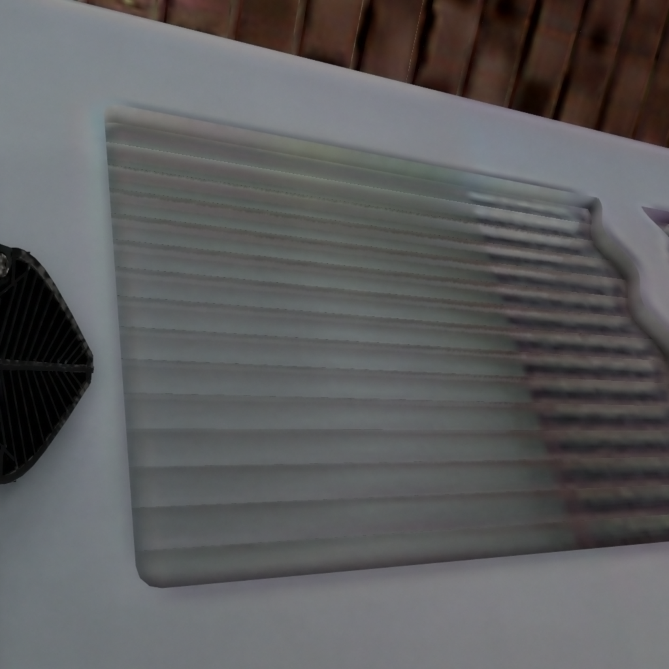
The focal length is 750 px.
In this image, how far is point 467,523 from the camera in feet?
0.80

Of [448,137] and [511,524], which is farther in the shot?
[448,137]

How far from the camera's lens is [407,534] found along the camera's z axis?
233mm

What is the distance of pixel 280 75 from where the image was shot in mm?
334

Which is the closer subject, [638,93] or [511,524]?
[511,524]

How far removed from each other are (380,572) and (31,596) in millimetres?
92

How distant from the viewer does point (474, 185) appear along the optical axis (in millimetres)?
360

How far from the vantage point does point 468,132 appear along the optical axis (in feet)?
1.22

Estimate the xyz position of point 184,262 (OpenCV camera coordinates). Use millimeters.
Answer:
(-52, -25, 259)

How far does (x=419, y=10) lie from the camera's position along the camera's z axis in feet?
2.31

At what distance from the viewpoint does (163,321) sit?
0.791 ft

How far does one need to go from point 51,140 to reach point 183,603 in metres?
0.16

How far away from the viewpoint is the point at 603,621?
0.23 m

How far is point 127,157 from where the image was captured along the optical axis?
27.7 cm

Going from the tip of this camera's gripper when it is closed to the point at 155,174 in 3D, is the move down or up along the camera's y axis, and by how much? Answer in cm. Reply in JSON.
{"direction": "up", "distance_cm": 6.8}

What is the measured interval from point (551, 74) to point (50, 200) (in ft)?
2.20

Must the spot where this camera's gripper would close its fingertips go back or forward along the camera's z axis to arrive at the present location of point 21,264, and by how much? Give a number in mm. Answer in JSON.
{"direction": "back", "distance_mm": 34}

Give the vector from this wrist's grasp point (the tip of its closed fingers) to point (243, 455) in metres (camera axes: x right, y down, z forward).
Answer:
(0.046, 0.028, 0.034)

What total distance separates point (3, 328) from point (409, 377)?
0.511 ft

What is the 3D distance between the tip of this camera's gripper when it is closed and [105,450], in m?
0.03

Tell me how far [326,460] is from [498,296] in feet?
0.41

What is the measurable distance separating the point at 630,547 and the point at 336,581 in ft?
0.37

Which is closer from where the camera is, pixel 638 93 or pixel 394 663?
pixel 394 663

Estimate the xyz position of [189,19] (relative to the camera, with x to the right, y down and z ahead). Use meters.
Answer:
(-0.121, -0.263, 0.624)

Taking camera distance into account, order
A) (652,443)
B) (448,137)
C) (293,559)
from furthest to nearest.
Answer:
1. (448,137)
2. (652,443)
3. (293,559)

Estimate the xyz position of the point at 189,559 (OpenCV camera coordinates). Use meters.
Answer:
(-0.039, 0.060, 0.200)

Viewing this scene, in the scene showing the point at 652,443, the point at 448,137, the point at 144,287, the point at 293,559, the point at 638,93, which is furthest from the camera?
the point at 638,93
